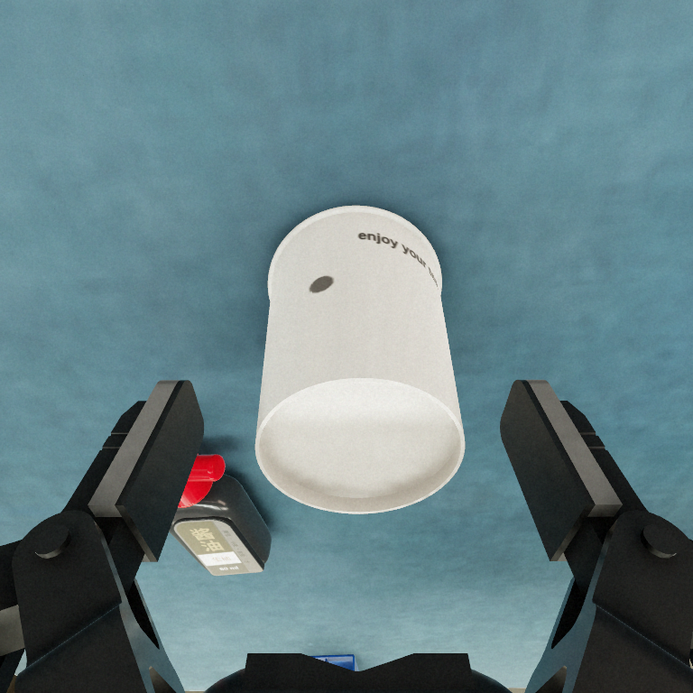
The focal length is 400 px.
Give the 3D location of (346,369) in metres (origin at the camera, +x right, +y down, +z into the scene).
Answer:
(0.000, 0.005, 0.088)

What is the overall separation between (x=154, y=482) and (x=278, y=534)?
0.775 ft

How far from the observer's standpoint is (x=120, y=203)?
150mm

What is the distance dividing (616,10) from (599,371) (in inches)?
5.77

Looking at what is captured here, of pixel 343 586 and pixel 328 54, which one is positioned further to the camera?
pixel 343 586

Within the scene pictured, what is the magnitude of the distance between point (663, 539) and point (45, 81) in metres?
0.200

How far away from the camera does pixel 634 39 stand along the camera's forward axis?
0.121 meters

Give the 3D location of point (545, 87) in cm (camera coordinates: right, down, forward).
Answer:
(6.4, -8.4, 12.8)

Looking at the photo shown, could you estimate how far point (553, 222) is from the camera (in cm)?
15.4

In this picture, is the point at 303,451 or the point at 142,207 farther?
the point at 142,207

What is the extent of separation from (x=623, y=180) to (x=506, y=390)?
10.6 cm

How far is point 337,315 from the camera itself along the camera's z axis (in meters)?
0.103

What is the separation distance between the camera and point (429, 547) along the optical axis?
0.996 ft

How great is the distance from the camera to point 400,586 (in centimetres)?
34.3

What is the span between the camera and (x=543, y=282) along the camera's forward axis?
0.170 metres

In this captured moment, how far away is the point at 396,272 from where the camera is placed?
121mm

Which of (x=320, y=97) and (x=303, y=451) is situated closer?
(x=303, y=451)

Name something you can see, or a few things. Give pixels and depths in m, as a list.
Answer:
- white paper cup (347,306): 0.105 m
- black bottle (224,538): 0.237 m
